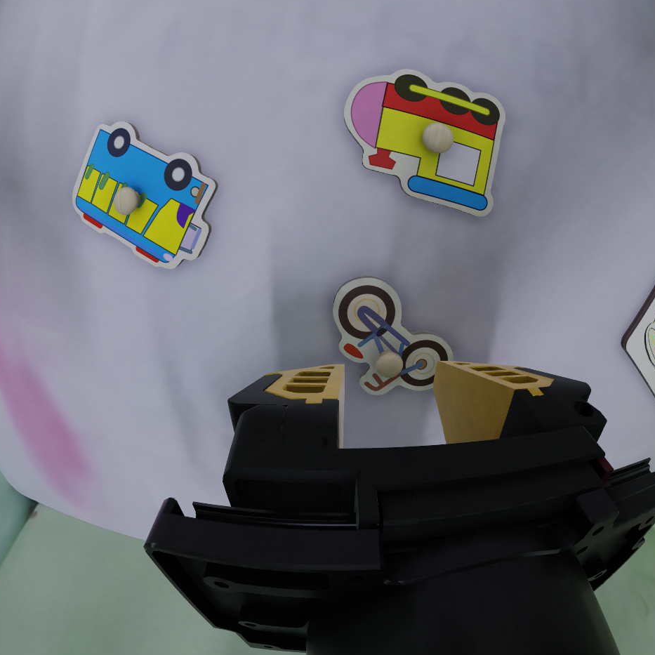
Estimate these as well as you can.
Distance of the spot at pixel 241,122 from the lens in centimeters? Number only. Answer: 12.0
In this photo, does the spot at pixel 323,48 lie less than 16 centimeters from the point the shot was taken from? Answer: Yes
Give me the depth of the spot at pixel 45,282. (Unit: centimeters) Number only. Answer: 14.9
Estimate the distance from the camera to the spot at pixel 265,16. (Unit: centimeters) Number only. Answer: 9.9
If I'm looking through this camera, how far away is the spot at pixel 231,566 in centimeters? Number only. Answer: 4.0
